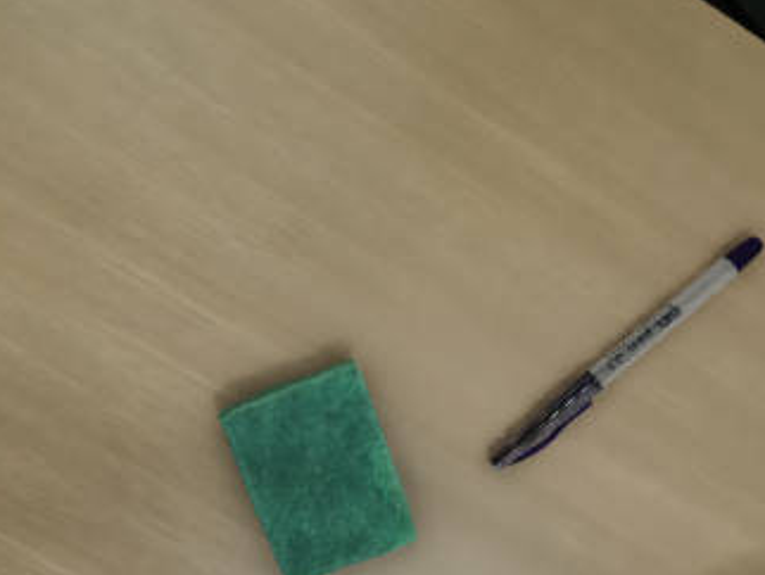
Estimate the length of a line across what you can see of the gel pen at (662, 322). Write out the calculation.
True size ≈ 8.9 cm
Edge pixels: (596, 378), (760, 240)
Apparent size = √((760 - 596)² + (378 - 240)²) = 214 px
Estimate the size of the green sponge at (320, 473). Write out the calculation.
True size ≈ 8.3 cm
Edge pixels: (285, 382), (354, 562)
Apparent size = √((354 - 285)² + (562 - 382)²) = 193 px
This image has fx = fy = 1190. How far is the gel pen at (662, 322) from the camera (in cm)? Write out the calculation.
Depth = focal length × true size / apparent size = 1190 × 8.9 / 214 = 49.5 cm
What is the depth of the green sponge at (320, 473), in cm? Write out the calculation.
Depth = focal length × true size / apparent size = 1190 × 8.3 / 193 = 51.2 cm
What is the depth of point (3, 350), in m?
0.489
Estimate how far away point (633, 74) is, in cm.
48.6
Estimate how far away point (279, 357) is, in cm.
50.0
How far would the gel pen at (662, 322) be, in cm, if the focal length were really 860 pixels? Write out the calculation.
Depth = focal length × true size / apparent size = 860 × 8.9 / 214 = 35.8 cm
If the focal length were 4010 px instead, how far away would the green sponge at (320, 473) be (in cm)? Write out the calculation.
Depth = focal length × true size / apparent size = 4010 × 8.3 / 193 = 172.5 cm
